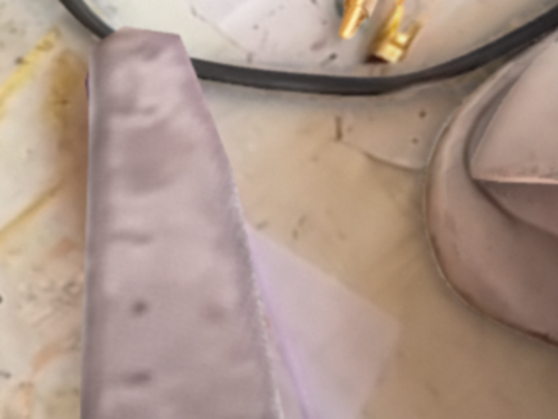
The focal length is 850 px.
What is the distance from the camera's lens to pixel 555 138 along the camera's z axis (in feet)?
0.566

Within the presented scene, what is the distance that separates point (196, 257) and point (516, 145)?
9.2 cm

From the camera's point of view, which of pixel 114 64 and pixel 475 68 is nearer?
pixel 114 64

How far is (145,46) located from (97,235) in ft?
0.097

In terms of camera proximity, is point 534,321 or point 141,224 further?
point 534,321

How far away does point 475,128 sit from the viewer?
203mm

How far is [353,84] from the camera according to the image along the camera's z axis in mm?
206

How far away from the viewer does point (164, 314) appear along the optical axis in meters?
0.114

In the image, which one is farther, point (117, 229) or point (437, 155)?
point (437, 155)

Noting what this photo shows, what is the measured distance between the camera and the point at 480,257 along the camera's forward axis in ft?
0.651

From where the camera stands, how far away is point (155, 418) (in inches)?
4.35

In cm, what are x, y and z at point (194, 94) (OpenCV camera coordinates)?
(-1.3, -1.7, 12.4)

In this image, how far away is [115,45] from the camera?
12.5 centimetres

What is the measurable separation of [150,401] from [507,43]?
141mm

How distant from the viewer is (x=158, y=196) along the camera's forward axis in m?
0.119

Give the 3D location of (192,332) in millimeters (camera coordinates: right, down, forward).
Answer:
(-12, 16, 114)

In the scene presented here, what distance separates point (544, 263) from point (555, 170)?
3.9cm
